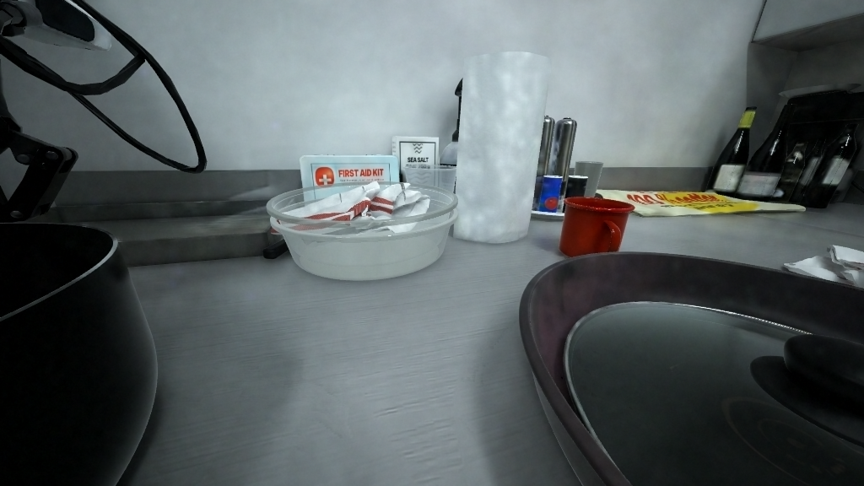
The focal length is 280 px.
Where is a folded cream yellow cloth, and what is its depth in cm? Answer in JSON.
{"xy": [696, 202], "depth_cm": 78.9}
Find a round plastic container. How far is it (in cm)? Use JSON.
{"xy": [369, 251], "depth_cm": 30.6}
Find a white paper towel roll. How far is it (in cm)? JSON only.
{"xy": [485, 122], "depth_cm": 41.0}
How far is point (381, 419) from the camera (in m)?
0.166
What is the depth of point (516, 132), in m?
0.410
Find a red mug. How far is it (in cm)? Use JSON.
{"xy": [592, 224], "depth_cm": 37.7}
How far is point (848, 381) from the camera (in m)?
0.123
